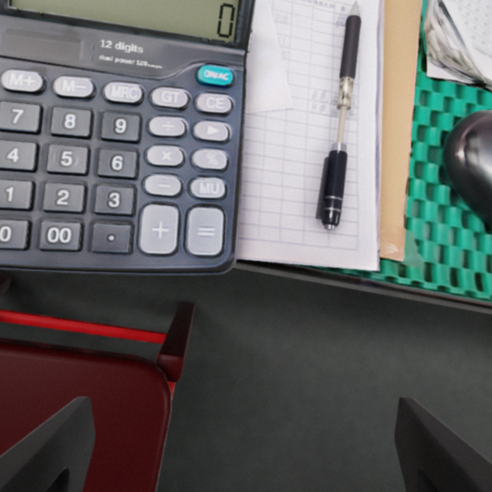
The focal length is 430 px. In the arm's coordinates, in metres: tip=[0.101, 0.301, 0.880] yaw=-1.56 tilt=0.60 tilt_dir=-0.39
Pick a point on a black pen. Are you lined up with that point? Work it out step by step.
Black pen: pixel (336, 156)
Going straight down, the gripper lands at: (146, 298)
Error right in the image ≈ 0.077 m
Error up in the image ≈ 0.101 m
Image right, in the arm's axes = (cos(yaw), sin(yaw)) = (cos(-1.56), sin(-1.56)) = (0.011, -1.000)
Image up, in the arm's axes = (-sin(yaw), cos(yaw)) = (1.000, 0.011)
Move = error right × image right + error up × image up = 0.077 × (0.011, -1.000) + 0.101 × (1.000, 0.011) = (0.102, -0.076) m
Target = tip + move = (0.101, 0.301) + (0.102, -0.076) = (0.203, 0.225) m
Distance to move = √(0.102² + (-0.076)²) = 0.127 m
Lined up (within 0.02 m)? 0.127 ≥ 0.02, so no
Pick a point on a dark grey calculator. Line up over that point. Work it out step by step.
Dark grey calculator: pixel (98, 139)
Going straight down, the gripper lands at: (146, 298)
Error right in the image ≈ -0.049 m
Error up in the image ≈ 0.098 m
Image right, in the arm's axes = (cos(yaw), sin(yaw)) = (cos(-1.56), sin(-1.56)) = (0.011, -1.000)
Image up, in the arm's axes = (-sin(yaw), cos(yaw)) = (1.000, 0.011)
Move = error right × image right + error up × image up = -0.049 × (0.011, -1.000) + 0.098 × (1.000, 0.011) = (0.097, 0.050) m
Target = tip + move = (0.101, 0.301) + (0.097, 0.050) = (0.198, 0.351) m
Distance to move = √(0.097² + 0.050²) = 0.109 m
Lined up before moving (within 0.02 m)? 0.109 ≥ 0.02, so no
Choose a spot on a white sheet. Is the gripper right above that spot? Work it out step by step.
White sheet: pixel (451, 78)
Going straight down, the gripper lands at: (146, 298)
Error right in the image ≈ 0.178 m
Error up in the image ≈ 0.173 m
Image right, in the arm's axes = (cos(yaw), sin(yaw)) = (cos(-1.56), sin(-1.56)) = (0.011, -1.000)
Image up, in the arm's axes = (-sin(yaw), cos(yaw)) = (1.000, 0.011)
Move = error right × image right + error up × image up = 0.178 × (0.011, -1.000) + 0.173 × (1.000, 0.011) = (0.175, -0.176) m
Target = tip + move = (0.101, 0.301) + (0.175, -0.176) = (0.276, 0.125) m
Distance to move = √(0.175² + (-0.176)²) = 0.248 m
Lined up (within 0.02 m)? 0.248 ≥ 0.02, so no
